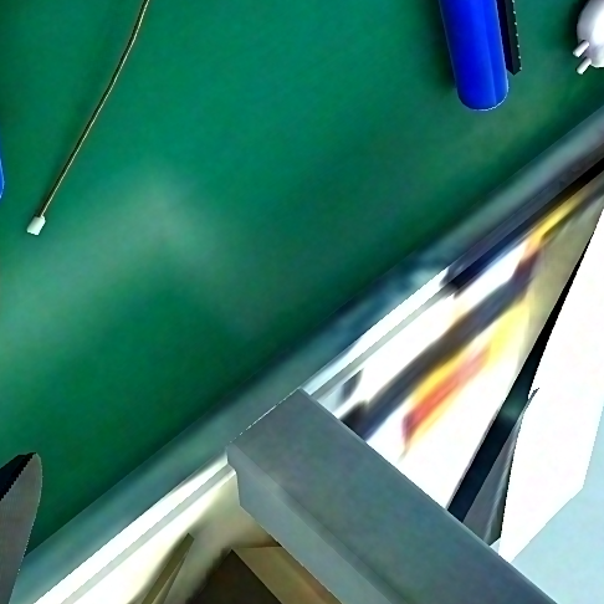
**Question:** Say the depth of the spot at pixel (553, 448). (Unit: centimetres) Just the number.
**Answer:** 69.0

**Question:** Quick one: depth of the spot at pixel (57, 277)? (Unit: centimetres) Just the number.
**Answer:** 32.3

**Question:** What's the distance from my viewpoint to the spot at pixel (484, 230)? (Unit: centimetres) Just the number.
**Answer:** 48.8

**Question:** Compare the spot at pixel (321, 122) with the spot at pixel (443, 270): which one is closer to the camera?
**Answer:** spot at pixel (321, 122)

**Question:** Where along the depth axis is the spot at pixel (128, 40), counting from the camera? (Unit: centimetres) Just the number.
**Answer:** 28.8

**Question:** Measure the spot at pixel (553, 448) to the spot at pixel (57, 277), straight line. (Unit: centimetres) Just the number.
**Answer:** 44.2

